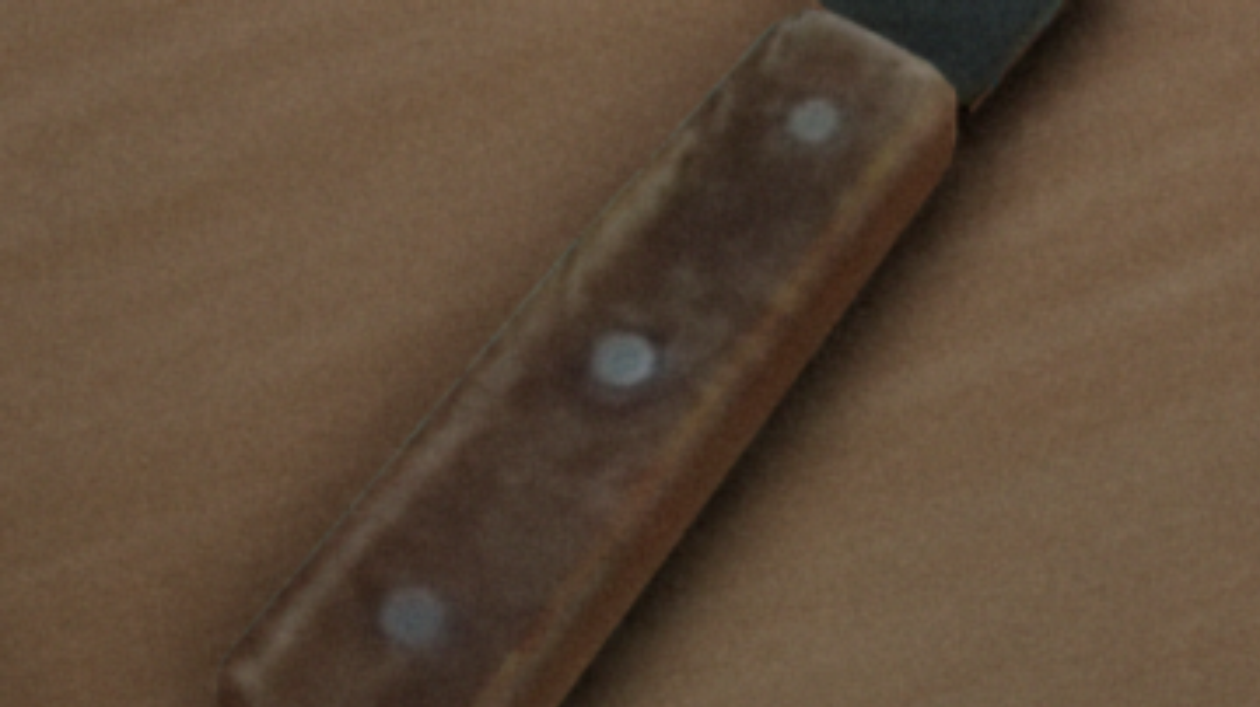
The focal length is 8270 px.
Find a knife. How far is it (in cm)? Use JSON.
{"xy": [460, 673], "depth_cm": 74.9}
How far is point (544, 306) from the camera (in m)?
0.771
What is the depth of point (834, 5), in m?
0.795
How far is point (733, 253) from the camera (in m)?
0.773
